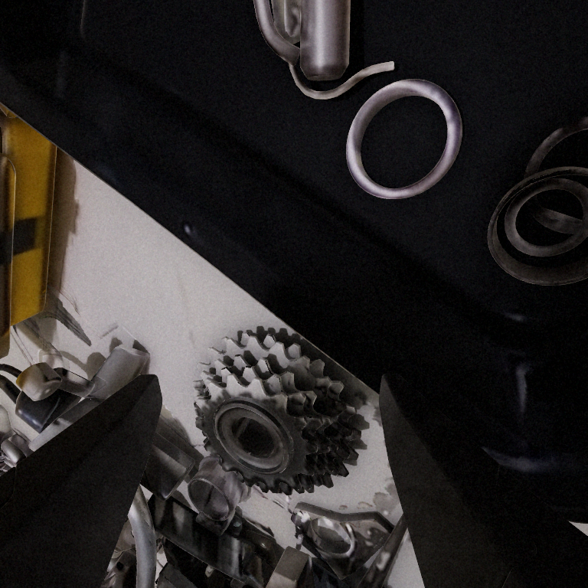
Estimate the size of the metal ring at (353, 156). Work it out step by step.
Real span ≈ 3.5 cm
Edge pixels: (365, 101), (441, 177)
Apparent span = √((441 - 365)² + (177 - 101)²) = 107 px
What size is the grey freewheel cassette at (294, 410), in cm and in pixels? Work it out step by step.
Real span ≈ 7.8 cm
Edge pixels: (195, 419), (355, 406)
Apparent span = √((355 - 195)² + (419 - 406)²) = 161 px
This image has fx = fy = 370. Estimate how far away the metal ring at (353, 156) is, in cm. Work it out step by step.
Distance from the camera = focal length × real span / apparent span = 370 × 3.5 / 107 = 12.1 cm
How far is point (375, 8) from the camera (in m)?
0.12
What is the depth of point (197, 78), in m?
0.15
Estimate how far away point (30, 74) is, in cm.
15.9
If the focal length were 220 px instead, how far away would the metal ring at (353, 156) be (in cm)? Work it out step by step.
Distance from the camera = focal length × real span / apparent span = 220 × 3.5 / 107 = 7.2 cm
